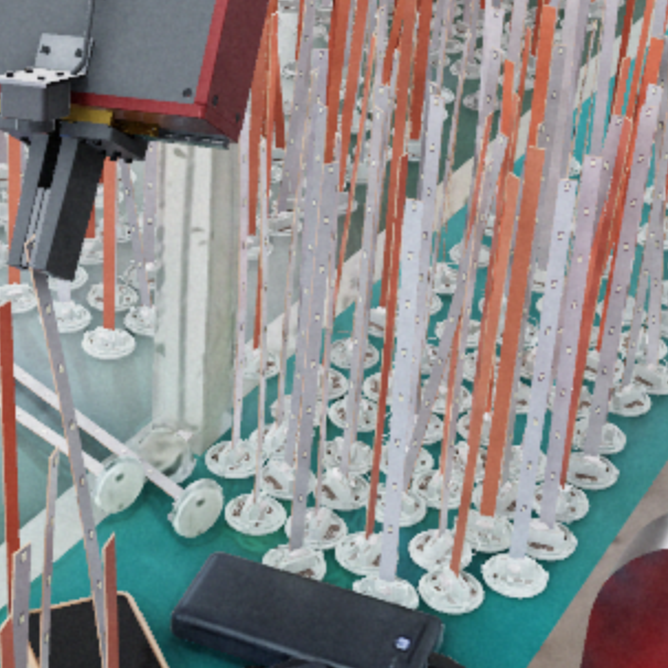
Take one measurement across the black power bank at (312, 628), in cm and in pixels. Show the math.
Real span ≈ 15.7 cm
Opposite edges: (187, 588), (427, 665)
Apparent span = √((427 - 187)² + (665 - 588)²) = 252 px
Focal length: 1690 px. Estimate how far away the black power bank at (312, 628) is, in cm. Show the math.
Depth = focal length · real span / apparent span = 1690 · 15.7 / 252 = 105.3 cm
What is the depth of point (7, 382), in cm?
86.1
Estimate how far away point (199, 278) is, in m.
1.16
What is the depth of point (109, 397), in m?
1.29
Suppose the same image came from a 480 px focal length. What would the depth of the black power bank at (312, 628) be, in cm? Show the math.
Depth = focal length · real span / apparent span = 480 · 15.7 / 252 = 29.9 cm
